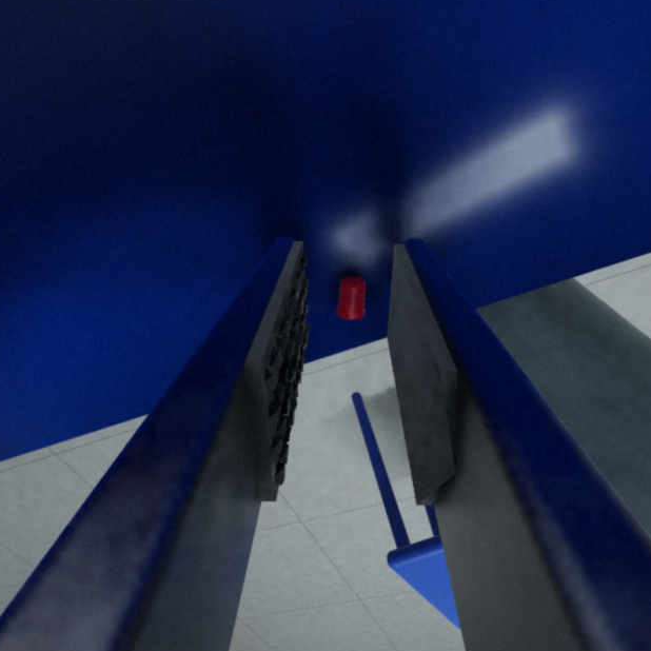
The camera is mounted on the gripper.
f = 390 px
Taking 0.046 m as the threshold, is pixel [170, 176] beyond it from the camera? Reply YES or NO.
YES
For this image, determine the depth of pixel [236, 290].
The camera is 0.115 m from pixel [236, 290].
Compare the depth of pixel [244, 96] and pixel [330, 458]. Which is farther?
Pixel [330, 458] is the farther one.
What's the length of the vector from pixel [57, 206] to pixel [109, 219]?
About 0.014 m.
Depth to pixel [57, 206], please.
Somewhere near 0.104 m.
